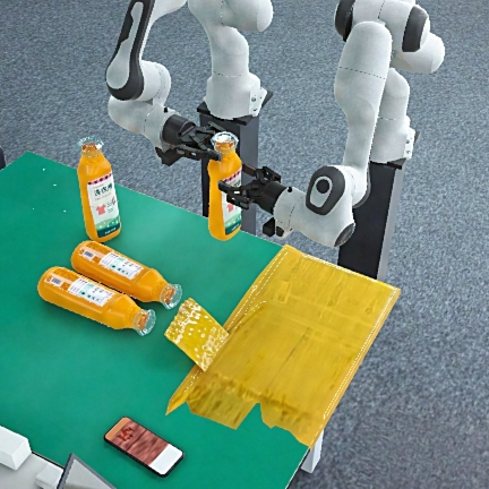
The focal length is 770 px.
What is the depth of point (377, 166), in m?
2.249
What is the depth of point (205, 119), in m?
2.384
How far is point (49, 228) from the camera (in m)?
2.037
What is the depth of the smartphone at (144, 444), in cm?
156.3
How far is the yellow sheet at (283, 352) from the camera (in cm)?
188.0
